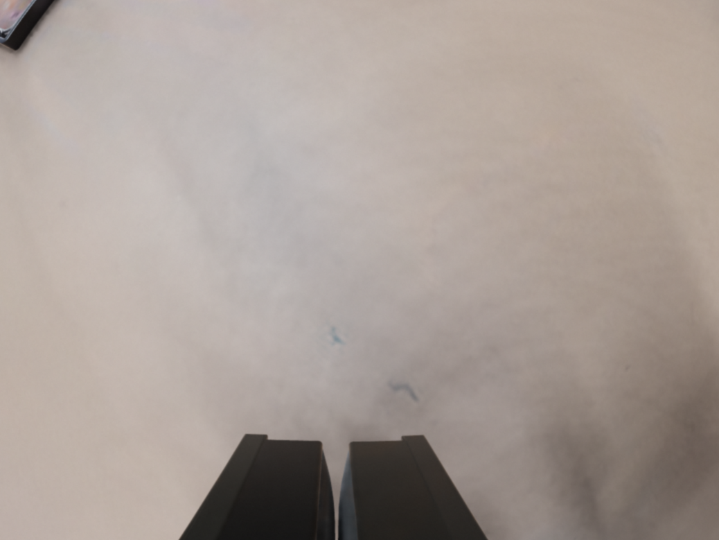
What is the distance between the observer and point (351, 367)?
16.4cm

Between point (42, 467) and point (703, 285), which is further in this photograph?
point (703, 285)

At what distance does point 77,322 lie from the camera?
15.9 centimetres

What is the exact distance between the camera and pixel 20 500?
0.493 ft

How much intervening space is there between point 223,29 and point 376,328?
0.153m

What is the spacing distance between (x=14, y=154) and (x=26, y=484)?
0.175 m

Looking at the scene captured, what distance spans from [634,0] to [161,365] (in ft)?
1.067

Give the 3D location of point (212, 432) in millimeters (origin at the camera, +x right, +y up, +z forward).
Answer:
(-61, -68, 159)

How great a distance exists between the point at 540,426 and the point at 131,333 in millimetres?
183

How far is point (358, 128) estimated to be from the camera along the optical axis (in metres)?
0.169

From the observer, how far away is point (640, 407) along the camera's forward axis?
6.66 inches

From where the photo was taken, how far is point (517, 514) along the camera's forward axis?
0.537 ft

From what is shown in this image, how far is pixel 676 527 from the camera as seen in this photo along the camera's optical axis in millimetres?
167

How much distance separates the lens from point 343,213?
0.167 m

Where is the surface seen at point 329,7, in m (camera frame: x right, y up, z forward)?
(-0.012, 0.123, 0.172)
